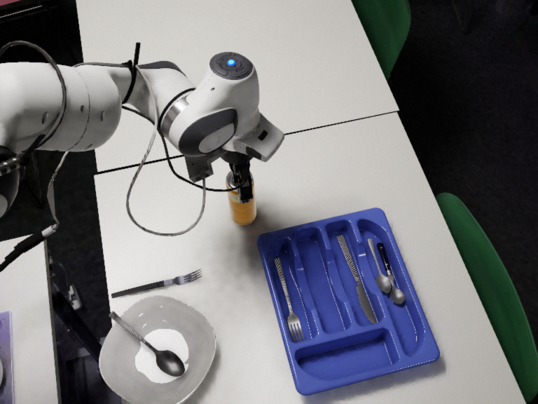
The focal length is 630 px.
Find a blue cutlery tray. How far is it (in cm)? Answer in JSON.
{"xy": [363, 352], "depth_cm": 124.2}
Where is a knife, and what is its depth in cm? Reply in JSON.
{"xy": [369, 311], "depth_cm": 128.1}
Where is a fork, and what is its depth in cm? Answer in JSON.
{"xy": [292, 320], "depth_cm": 127.3}
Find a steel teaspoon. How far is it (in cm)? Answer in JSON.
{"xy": [383, 287], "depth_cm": 130.4}
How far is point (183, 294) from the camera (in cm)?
131.2
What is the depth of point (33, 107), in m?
0.730
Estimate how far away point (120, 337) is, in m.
1.239
